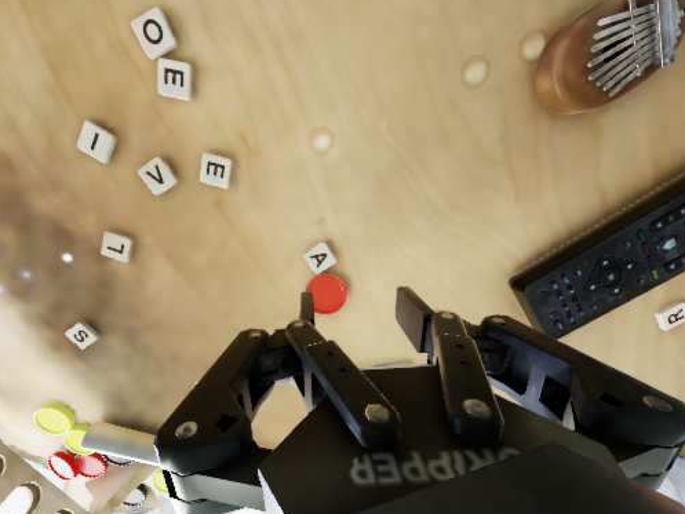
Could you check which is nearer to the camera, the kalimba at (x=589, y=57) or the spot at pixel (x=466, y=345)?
spot at pixel (x=466, y=345)
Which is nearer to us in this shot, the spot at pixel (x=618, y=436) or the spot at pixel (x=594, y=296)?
spot at pixel (x=618, y=436)
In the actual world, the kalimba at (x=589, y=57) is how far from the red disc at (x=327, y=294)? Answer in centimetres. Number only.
20.1
